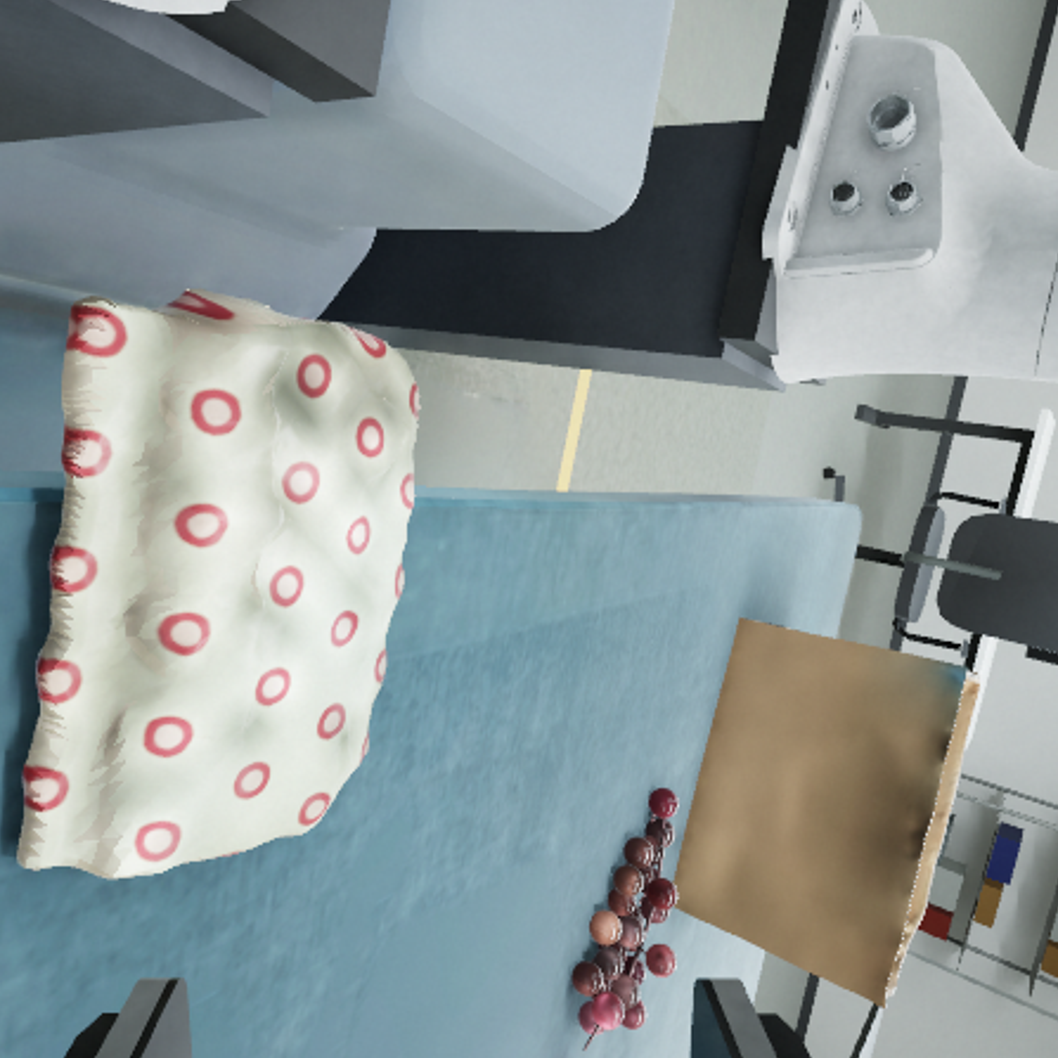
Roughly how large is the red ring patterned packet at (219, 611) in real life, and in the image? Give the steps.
Real size ≈ 14.3 cm
Edge pixels: (195, 861), (251, 300)
Size in the image = √((251 - 195)² + (861 - 300)²) = 564 px
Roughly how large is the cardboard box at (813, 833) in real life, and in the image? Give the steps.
Real size ≈ 23.4 cm
Edge pixels: (781, 958), (863, 644)
Size in the image = √((863 - 781)² + (958 - 644)²) = 325 px
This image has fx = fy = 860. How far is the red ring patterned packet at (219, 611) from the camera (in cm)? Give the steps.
Depth = focal length × real size / size in the image = 860 × 14.3 / 564 = 21.8 cm
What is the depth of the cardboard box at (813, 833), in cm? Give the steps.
Depth = focal length × real size / size in the image = 860 × 23.4 / 325 = 61.9 cm
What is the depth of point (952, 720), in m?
0.572
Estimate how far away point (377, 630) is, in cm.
25.4
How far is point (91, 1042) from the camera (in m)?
0.132
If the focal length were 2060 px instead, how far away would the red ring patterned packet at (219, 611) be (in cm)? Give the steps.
Depth = focal length × real size / size in the image = 2060 × 14.3 / 564 = 52.2 cm
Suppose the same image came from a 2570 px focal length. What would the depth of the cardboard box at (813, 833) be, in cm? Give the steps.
Depth = focal length × real size / size in the image = 2570 × 23.4 / 325 = 185.0 cm
